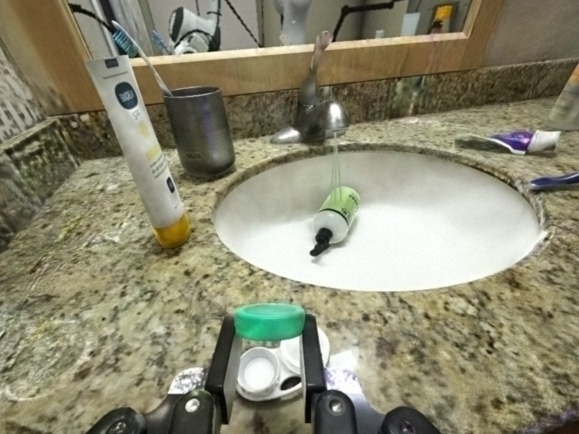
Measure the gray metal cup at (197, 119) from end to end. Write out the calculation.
Actual size ≈ 13.4 cm
Edge pixels: (190, 87), (210, 176)
Size in pixels = sqrt((210 - 190)^2 + (176 - 87)^2) = 91 px
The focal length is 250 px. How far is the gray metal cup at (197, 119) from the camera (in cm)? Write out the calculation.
Depth = focal length * actual size / size in pixels = 250 * 13.4 / 91 = 36.8 cm
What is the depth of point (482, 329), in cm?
17.5
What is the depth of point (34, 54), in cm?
37.0
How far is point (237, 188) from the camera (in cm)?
42.7
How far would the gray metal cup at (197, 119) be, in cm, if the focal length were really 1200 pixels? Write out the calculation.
Depth = focal length * actual size / size in pixels = 1200 * 13.4 / 91 = 176.7 cm
